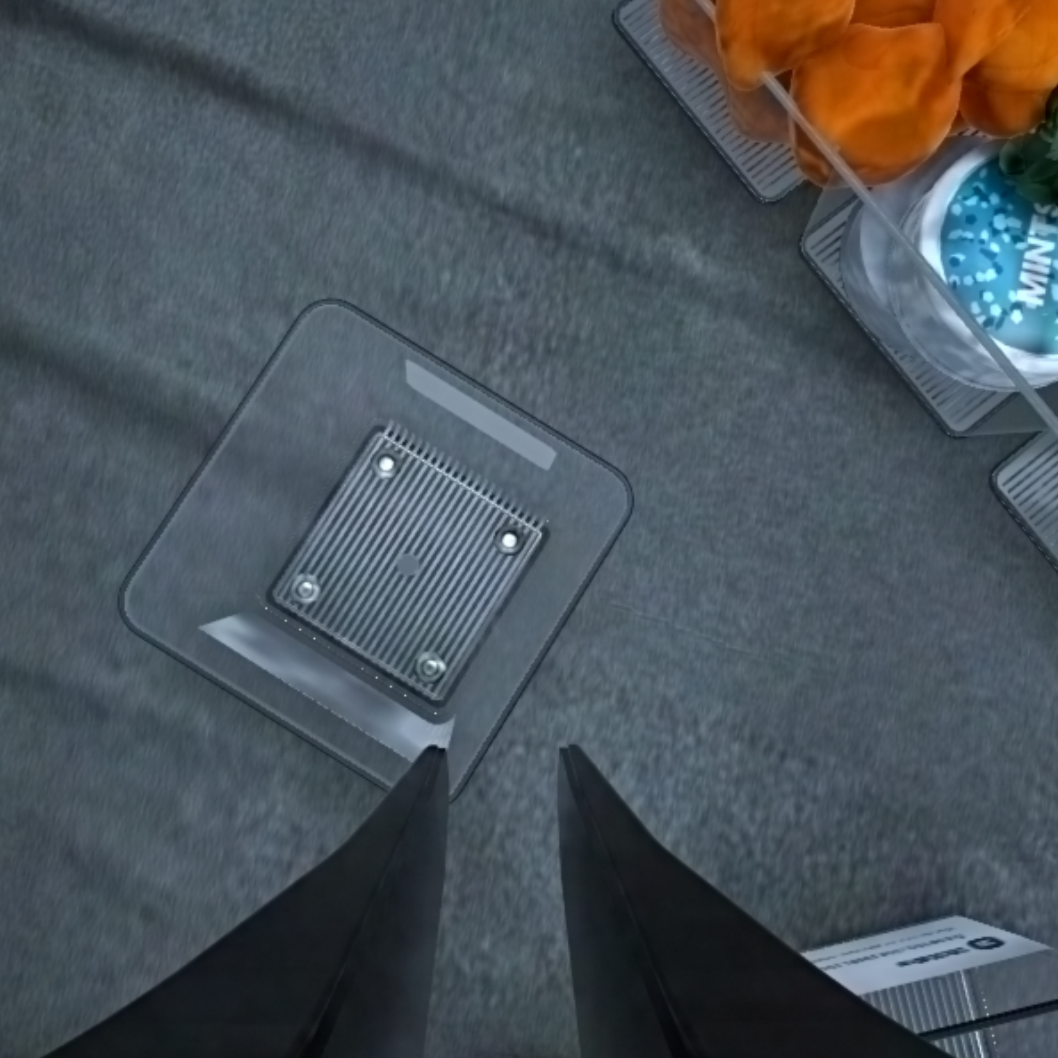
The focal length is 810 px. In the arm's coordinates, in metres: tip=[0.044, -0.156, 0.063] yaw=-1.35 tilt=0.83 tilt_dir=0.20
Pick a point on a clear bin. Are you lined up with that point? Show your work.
Clear bin: pixel (428, 569)
Going straight down, the gripper lands at: (496, 691)
Error right in the picture ≈ -0.022 m
Error up in the picture ≈ 0.037 m
Picture right, in the arm's axes = (cos(yaw), sin(yaw)) = (cos(-1.35), sin(-1.35)) = (0.219, -0.976)
Picture up, in the arm's axes = (-sin(yaw), cos(yaw)) = (0.976, 0.219)
Move = error right * picture right + error up * picture up = -0.022 * (0.219, -0.976) + 0.037 * (0.976, 0.219) = (0.031, 0.030) m
Goal = tip + move = (0.044, -0.156) + (0.031, 0.030) = (0.075, -0.126) m
Distance to move = sqrt(0.031^2 + 0.030^2) = 0.043 m
Lined up (within 0.02 m)? 0.043 >= 0.02, so no
